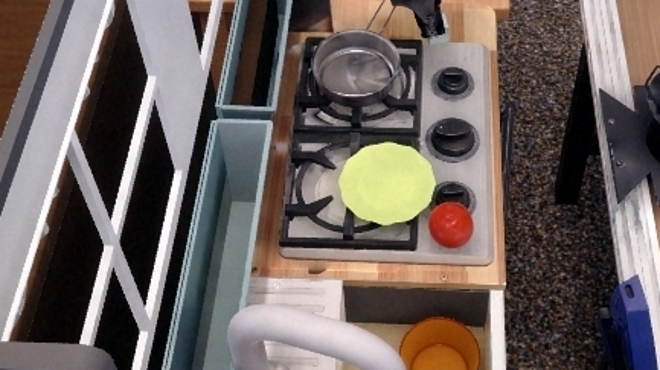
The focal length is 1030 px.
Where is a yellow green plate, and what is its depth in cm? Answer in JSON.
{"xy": [375, 185], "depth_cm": 104.3}
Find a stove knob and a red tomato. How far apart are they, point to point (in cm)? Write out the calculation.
Stove knob: pixel (462, 134), depth ≈ 109.2 cm
Red tomato: pixel (445, 223), depth ≈ 99.5 cm
Offset across the image ≈ 8.1 cm
Depth offset = 109.2 - 99.5 = 9.7 cm
Total distance = √(offset across the image² + depth offset²) = √(8.1² + 9.7²) = 12.6 cm
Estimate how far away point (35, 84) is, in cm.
50.0
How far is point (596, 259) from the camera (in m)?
1.63
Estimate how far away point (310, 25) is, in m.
1.22
